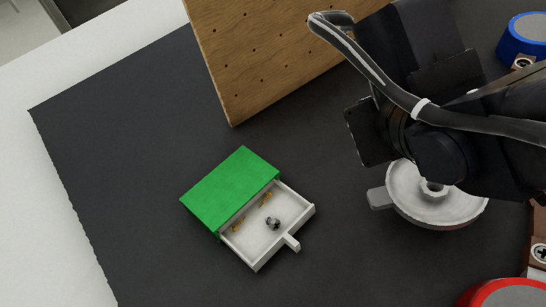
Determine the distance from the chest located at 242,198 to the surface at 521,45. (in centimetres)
49.2

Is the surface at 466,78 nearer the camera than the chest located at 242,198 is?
Yes

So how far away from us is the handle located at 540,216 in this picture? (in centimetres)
44.9

